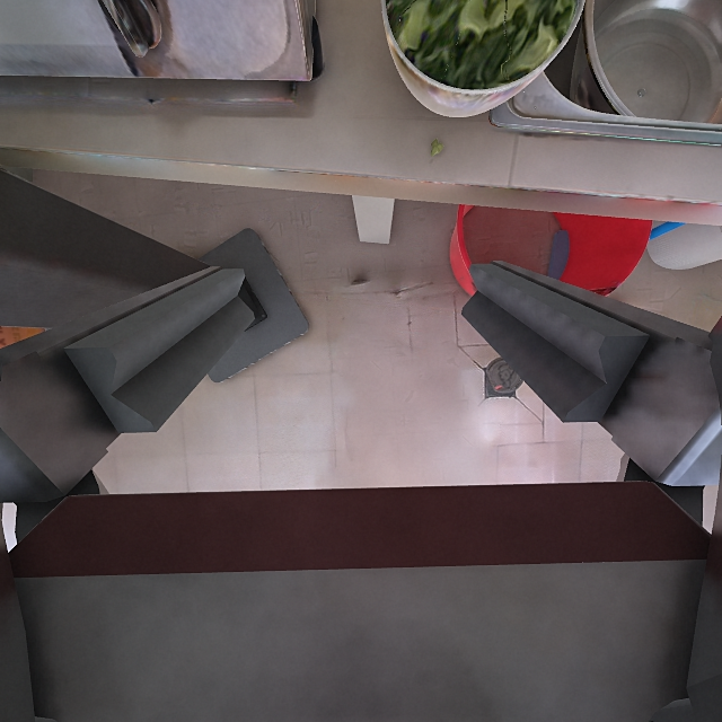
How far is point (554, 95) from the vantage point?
28.3cm

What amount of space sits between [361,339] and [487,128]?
2.371 feet

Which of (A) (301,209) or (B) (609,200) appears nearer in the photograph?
(B) (609,200)

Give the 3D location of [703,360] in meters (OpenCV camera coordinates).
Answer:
(0.048, 0.000, 0.038)

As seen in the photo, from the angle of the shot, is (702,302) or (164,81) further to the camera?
(702,302)

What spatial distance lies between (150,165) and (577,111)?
0.48m

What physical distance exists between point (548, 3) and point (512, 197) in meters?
0.14

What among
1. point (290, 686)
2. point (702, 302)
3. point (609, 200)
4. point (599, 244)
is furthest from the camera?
point (702, 302)

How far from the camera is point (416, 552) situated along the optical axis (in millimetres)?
16

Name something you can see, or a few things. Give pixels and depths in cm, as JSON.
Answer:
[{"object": "floor drain", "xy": [505, 373], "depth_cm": 94.9}]

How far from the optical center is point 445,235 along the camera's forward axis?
0.93 meters

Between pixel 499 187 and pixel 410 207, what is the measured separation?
731 millimetres

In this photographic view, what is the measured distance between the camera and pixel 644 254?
0.89m

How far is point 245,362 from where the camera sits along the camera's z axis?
98.0 cm

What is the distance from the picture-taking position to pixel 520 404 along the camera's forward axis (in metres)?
0.95

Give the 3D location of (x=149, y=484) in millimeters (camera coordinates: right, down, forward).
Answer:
(-843, 492, 1069)

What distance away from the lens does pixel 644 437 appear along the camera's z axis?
0.05 metres

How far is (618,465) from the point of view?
0.95 m
